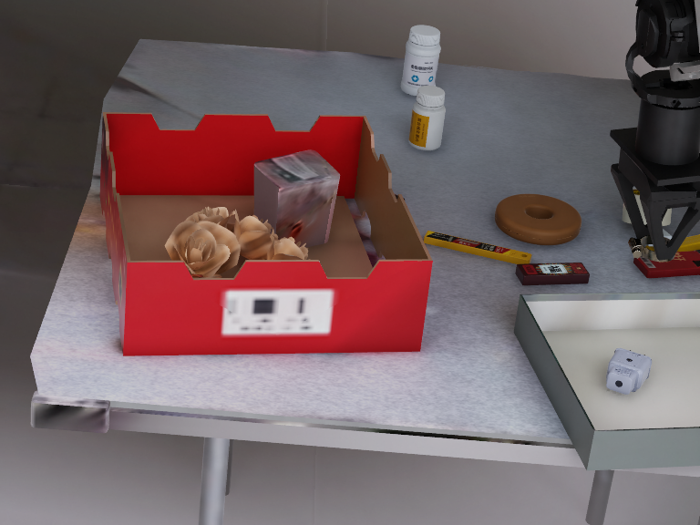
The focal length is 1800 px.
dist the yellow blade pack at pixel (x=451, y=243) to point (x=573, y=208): 0.5 feet.
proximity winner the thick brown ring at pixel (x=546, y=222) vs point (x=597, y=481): The thick brown ring at pixel (x=546, y=222).
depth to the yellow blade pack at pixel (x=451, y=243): 5.7 feet.
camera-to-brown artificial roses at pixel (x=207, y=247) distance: 5.3 feet.
